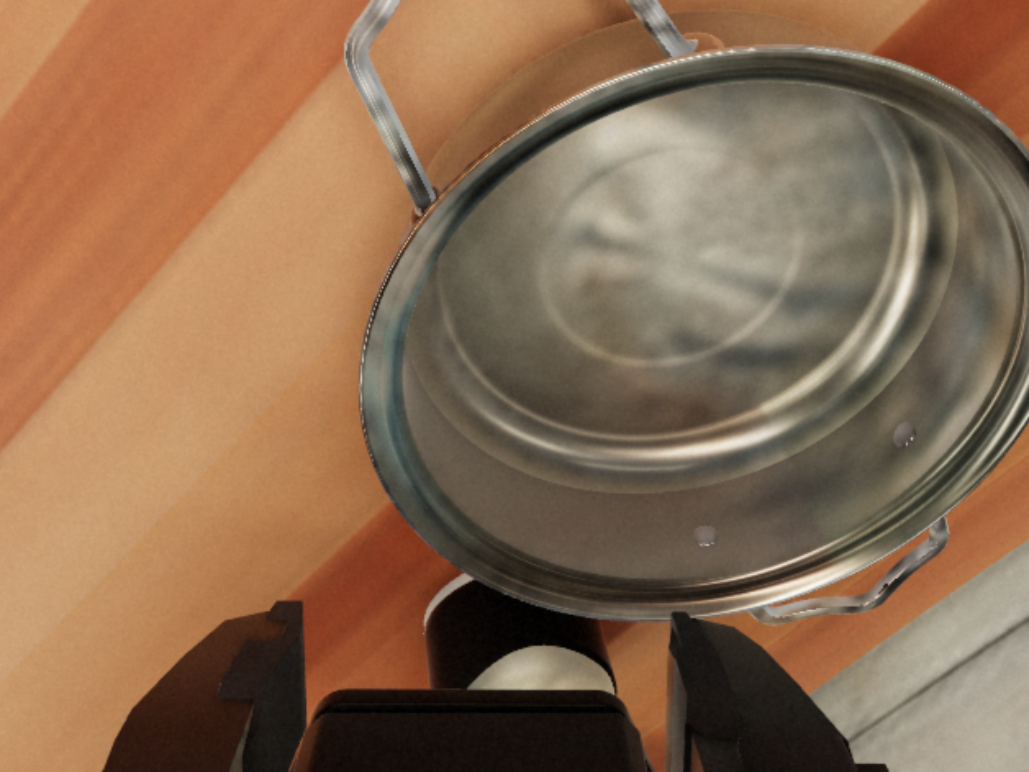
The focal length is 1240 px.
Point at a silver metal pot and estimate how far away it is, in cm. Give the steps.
Position in the image: (800, 287)
Edges: (512, 596), (789, 19)
Size in the image = √((789 - 512)² + (596 - 19)²) = 640 px
Actual size ≈ 9.5 cm
Depth = focal length × actual size / size in the image = 1240 × 9.5 / 640 = 18.4 cm
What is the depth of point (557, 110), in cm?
14.4
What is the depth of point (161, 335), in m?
0.192
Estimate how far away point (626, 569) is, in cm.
19.7
